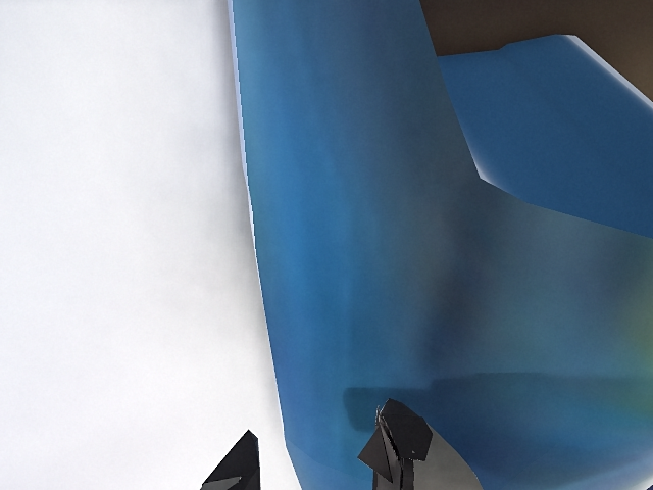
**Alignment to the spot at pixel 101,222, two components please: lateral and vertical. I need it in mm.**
left: 65 millimeters, then up: 77 millimeters

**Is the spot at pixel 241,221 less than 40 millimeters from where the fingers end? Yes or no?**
no

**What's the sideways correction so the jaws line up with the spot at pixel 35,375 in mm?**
left: 100 millimeters

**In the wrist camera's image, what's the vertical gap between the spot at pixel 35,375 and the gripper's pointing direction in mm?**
up: 19 millimeters

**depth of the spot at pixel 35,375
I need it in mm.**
160 millimeters

